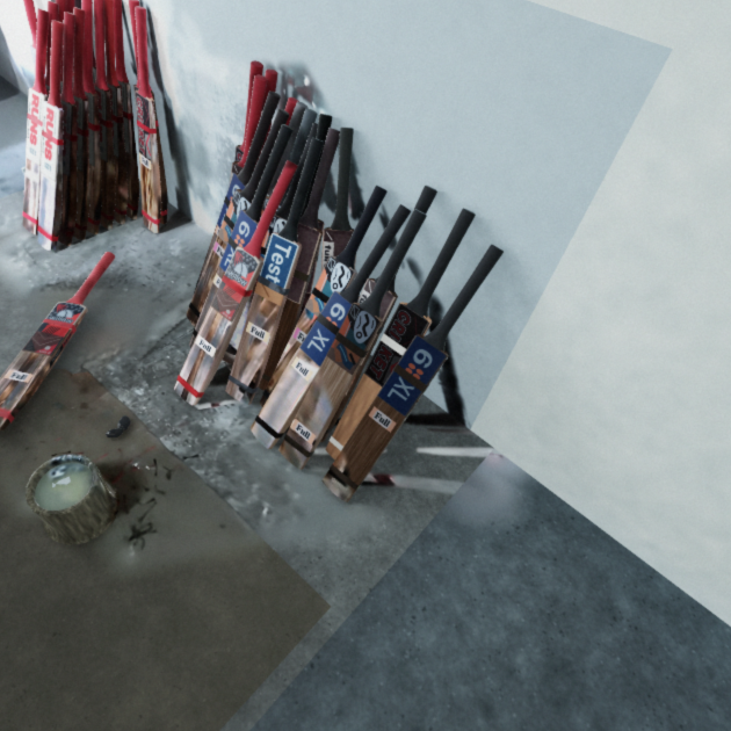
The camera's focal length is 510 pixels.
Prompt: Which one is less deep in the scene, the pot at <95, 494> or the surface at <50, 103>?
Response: The pot at <95, 494>

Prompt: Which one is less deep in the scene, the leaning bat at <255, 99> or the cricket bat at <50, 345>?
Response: The leaning bat

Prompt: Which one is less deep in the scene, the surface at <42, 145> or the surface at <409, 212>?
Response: The surface at <409, 212>

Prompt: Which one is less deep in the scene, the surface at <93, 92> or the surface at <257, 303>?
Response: The surface at <257, 303>

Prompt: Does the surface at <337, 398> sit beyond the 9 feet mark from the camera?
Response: No

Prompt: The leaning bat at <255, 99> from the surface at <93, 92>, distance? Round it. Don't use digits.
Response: Three feet

